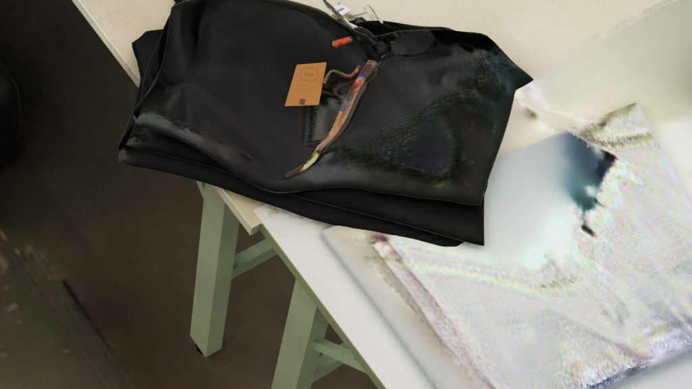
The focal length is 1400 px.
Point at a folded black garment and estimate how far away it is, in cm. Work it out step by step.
Pixel: (289, 94)
Endpoints: (150, 87), (511, 109)
Apparent span = √((511 - 150)² + (109 - 87)²) = 362 px
Physical span ≈ 60.8 cm
Distance = focal length × physical span / apparent span = 1400 × 60.8 / 362 = 235.1 cm
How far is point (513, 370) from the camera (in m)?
2.186
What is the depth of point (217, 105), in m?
2.325
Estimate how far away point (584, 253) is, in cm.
232.5
